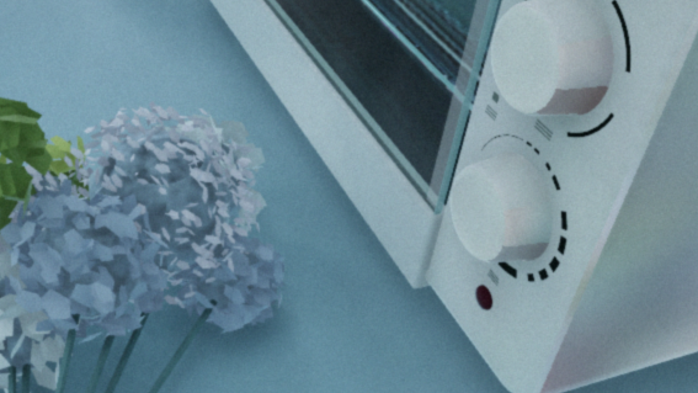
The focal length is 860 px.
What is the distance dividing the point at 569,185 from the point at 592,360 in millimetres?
75

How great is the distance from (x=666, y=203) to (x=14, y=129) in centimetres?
20.6

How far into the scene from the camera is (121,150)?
1.093 ft

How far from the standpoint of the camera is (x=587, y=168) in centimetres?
27.4

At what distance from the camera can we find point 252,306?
0.346m

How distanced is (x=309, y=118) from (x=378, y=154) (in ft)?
0.242

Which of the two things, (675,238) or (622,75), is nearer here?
(622,75)

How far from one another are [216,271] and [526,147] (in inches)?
5.07

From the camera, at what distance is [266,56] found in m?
0.488

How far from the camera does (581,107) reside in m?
0.265

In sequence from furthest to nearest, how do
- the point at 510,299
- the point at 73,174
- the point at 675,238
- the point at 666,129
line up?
the point at 73,174 > the point at 510,299 > the point at 675,238 > the point at 666,129

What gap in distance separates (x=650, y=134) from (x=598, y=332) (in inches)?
3.43

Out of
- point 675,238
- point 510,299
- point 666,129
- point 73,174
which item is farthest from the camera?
point 73,174

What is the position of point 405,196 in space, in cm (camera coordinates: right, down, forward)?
(2.3, 0.0, 37.2)

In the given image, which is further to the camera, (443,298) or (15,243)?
(443,298)

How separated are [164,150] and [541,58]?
0.146 metres

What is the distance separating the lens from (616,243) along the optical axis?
279 millimetres

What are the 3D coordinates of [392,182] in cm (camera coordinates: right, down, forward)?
(1.8, -0.6, 38.1)

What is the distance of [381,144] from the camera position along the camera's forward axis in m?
0.389

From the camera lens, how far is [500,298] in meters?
0.330

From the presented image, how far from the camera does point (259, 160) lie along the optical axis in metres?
0.398

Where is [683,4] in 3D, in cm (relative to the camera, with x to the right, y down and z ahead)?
(8.4, -4.9, 23.0)
